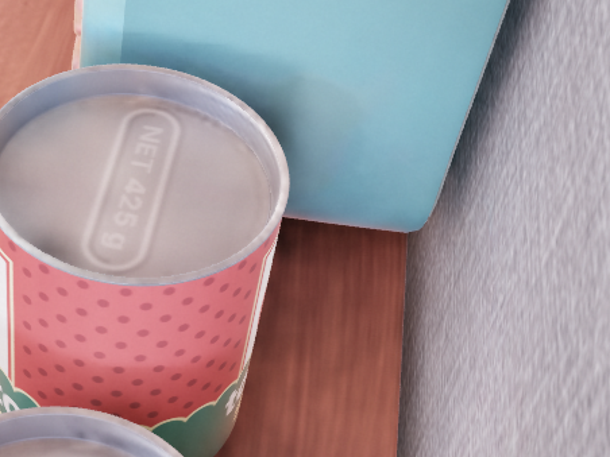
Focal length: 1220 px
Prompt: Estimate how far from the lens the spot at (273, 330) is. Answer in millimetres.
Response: 336 mm

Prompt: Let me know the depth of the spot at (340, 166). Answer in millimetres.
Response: 322 mm

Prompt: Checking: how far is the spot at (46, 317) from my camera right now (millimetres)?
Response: 247 mm

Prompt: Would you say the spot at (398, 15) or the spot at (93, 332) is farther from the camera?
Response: the spot at (398, 15)

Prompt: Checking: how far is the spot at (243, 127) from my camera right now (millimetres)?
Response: 276 mm

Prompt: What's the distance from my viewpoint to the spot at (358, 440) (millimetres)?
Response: 317 mm

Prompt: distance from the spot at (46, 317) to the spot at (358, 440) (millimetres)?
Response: 103 mm

